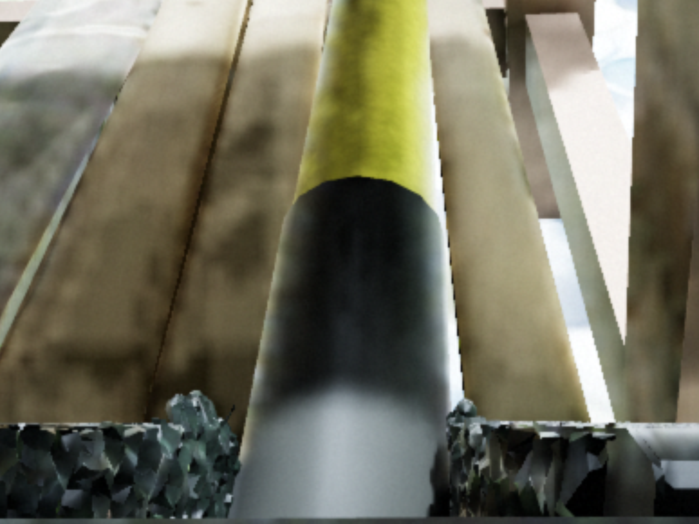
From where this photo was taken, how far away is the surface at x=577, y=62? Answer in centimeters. 27.2 cm
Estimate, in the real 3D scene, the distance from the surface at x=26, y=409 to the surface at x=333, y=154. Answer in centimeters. 7.2 cm
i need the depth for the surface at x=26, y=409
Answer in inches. 6.3 in
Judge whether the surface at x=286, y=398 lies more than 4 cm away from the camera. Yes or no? yes
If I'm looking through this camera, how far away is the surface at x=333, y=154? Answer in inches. 5.6 in
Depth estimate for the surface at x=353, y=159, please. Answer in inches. 5.5 in
